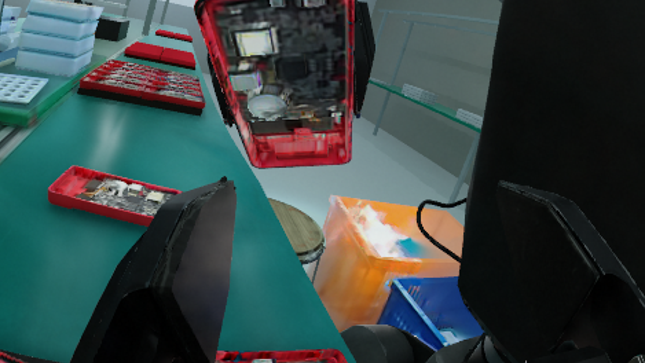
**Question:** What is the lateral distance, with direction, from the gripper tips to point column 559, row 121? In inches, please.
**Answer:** Right 3.9 in.

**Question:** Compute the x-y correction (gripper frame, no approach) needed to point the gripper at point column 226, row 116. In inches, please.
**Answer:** Left 2.6 in, down 0.5 in.

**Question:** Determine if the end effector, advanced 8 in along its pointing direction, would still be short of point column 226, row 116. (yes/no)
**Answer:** No.

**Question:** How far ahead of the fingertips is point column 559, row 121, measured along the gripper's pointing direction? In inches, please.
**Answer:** 2.1 in.

